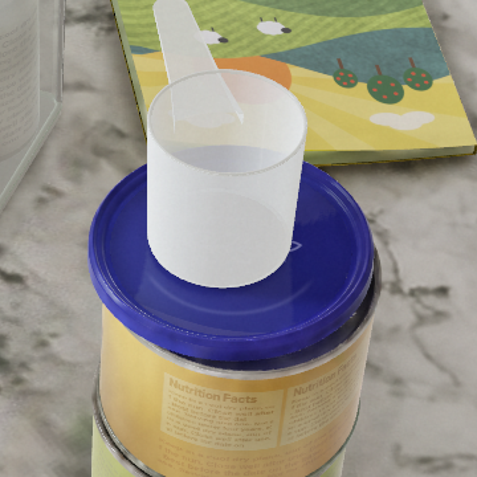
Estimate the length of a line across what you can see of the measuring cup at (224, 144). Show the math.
Actual span ~ 4.5 cm
Endpoints: (147, 140), (304, 150)
Apparent span = sqrt((304 - 147)**2 + (150 - 140)**2) = 157 px
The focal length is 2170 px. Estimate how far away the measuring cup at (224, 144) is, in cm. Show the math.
Depth = focal length * actual span / apparent span = 2170 * 4.5 / 157 = 62.2 cm
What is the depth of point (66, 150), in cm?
86.0
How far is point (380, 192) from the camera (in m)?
0.854
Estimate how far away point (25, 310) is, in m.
0.802
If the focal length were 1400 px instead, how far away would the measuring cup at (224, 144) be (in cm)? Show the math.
Depth = focal length * actual span / apparent span = 1400 * 4.5 / 157 = 40.1 cm
